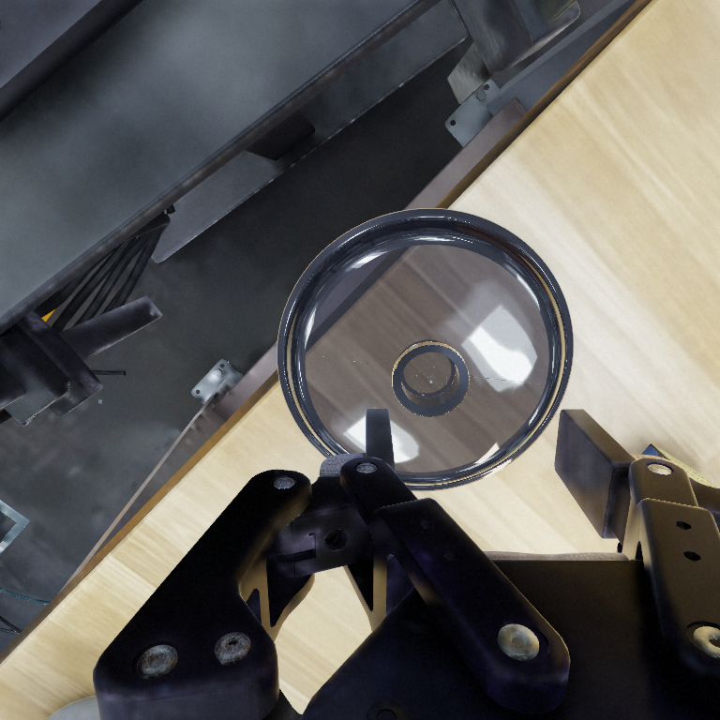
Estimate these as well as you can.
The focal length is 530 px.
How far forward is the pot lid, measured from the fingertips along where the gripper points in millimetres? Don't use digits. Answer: Forty-three millimetres
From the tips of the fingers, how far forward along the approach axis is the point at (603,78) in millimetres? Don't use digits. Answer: Sixty millimetres
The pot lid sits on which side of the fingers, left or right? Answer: Left
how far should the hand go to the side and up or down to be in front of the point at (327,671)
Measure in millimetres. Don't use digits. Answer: Left: fifty-four millimetres, then down: one hundred sixty-eight millimetres
